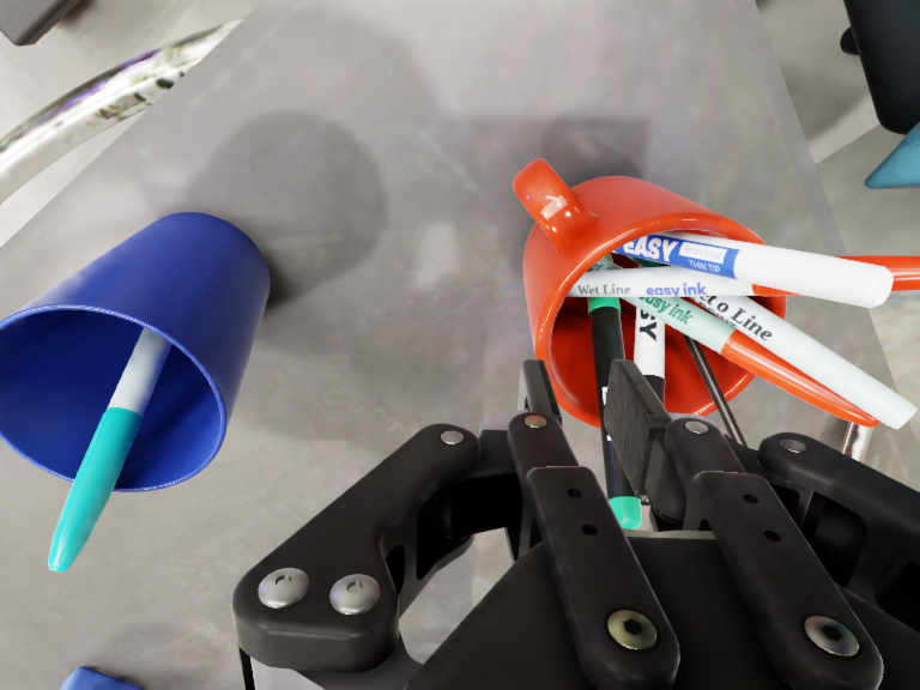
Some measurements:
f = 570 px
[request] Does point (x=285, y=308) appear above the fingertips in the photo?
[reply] yes
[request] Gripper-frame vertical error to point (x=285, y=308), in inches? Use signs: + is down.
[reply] +0.6
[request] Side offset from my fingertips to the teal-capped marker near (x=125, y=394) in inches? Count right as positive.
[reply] -6.1
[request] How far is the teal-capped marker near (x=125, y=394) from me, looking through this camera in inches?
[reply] 8.0
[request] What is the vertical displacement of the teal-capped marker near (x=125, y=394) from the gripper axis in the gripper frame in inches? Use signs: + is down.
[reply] +0.7
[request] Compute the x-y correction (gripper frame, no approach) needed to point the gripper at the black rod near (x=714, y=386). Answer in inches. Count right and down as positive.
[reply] +2.6, +1.0
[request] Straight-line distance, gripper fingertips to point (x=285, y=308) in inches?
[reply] 6.6
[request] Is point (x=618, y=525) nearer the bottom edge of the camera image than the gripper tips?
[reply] yes
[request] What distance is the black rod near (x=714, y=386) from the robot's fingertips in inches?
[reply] 3.4
